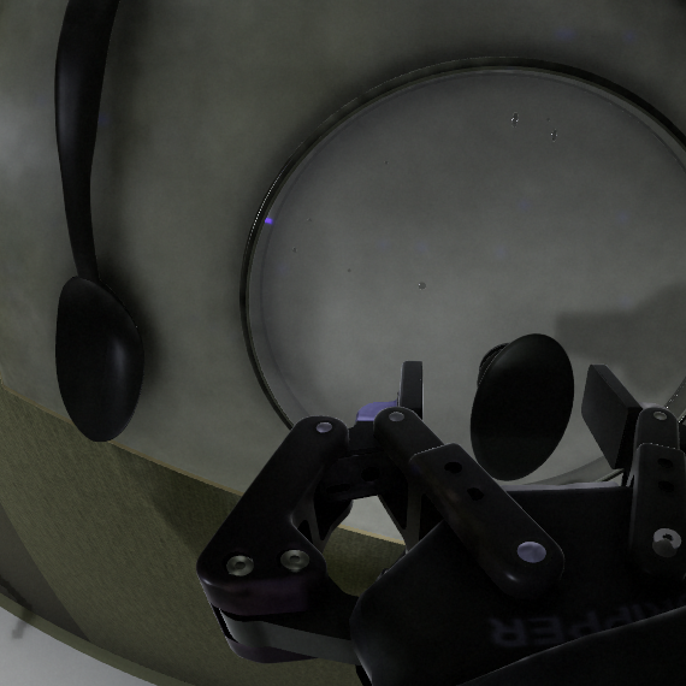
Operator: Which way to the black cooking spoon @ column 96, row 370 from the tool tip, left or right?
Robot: Left.
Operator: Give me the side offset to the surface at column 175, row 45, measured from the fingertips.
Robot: 13.2 cm left.
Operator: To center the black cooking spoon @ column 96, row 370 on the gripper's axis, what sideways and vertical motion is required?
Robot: 21.4 cm left; 2.0 cm down.
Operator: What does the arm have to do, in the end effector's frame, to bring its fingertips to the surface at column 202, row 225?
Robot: 12.9 cm left; 5.5 cm up; 3.8 cm forward.
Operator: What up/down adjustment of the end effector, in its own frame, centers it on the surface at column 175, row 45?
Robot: 13.6 cm up.
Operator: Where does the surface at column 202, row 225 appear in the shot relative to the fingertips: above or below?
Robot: Above.
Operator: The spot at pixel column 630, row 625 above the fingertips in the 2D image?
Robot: No.
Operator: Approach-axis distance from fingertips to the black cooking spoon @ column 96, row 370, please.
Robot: 4.1 cm.
